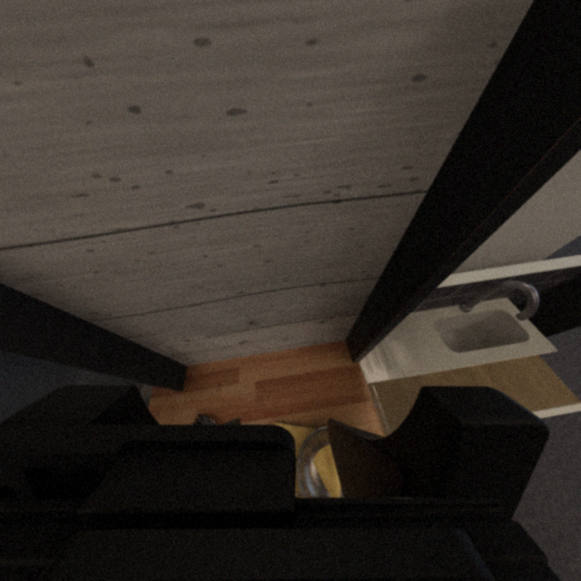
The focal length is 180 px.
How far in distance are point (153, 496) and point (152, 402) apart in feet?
1.383

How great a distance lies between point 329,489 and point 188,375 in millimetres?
294

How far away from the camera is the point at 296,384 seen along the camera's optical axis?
0.337m

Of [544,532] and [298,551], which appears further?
[544,532]

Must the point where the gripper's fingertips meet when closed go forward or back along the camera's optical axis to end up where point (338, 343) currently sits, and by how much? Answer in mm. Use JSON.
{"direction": "forward", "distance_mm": 240}

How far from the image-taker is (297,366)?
0.355 metres

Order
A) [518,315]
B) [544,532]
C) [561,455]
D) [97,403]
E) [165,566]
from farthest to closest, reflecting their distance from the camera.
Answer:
[561,455] → [544,532] → [518,315] → [97,403] → [165,566]

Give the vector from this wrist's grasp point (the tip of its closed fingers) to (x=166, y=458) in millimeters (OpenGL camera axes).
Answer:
(-16, 70, 105)

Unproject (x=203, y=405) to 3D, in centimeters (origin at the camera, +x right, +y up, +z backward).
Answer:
(-15.4, -20.4, -32.7)

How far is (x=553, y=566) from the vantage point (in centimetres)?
55.8

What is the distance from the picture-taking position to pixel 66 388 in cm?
4.4

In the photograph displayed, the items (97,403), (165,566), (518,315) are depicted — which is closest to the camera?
(165,566)

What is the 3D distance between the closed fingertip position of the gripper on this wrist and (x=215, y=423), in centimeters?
23.9

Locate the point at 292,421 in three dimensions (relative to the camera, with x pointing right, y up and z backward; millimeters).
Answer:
(4, -219, -306)

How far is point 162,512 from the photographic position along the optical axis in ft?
0.081

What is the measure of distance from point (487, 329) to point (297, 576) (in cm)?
63.3

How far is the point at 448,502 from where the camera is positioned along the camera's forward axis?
30 mm

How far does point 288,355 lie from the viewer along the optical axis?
1.206 ft

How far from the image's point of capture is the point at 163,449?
0.032 metres

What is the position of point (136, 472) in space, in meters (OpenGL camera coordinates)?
(-0.024, -0.028, -0.029)

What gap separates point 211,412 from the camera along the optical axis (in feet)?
1.049

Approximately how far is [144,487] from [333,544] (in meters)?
0.027

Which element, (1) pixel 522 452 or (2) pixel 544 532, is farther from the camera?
(2) pixel 544 532

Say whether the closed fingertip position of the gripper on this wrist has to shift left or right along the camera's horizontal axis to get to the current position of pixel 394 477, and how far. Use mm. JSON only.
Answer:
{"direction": "right", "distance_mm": 36}

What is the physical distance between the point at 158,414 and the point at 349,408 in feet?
1.089

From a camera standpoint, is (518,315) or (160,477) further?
(518,315)
